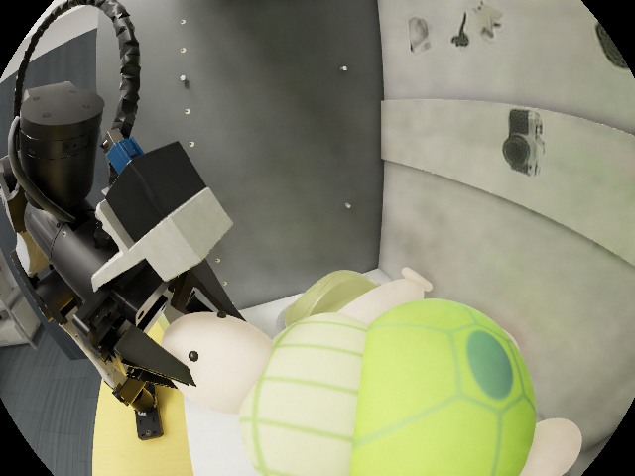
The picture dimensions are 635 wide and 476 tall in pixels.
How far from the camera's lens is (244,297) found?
0.290m

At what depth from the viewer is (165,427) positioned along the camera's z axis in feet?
1.213

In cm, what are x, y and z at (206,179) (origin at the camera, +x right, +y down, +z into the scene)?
(-10.7, -5.6, 21.7)

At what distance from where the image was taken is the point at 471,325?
0.380 ft

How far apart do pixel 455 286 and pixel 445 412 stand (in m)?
0.173

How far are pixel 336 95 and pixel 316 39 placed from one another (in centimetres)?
6.8

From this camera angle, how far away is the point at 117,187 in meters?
0.067

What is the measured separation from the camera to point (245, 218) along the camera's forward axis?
0.819 ft

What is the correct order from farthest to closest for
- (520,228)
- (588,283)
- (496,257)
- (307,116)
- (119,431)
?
(119,431) → (307,116) → (496,257) → (520,228) → (588,283)

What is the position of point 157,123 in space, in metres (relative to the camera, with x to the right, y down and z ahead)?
(-0.147, -0.105, 0.174)

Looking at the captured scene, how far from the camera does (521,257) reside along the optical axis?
0.480 feet

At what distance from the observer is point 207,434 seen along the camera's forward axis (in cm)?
14.7

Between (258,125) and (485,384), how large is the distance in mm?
260

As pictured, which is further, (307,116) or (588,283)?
(307,116)

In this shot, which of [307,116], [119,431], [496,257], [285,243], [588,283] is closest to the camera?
[588,283]

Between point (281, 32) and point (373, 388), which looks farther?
point (281, 32)

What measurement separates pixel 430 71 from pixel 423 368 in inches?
9.50

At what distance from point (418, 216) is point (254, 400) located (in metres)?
0.236

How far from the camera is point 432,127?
197 mm

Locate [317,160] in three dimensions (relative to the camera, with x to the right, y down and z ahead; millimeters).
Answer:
(1, -84, 255)

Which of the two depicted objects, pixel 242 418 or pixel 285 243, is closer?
pixel 242 418

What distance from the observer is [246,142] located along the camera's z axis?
217 millimetres

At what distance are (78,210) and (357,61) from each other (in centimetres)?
29.4
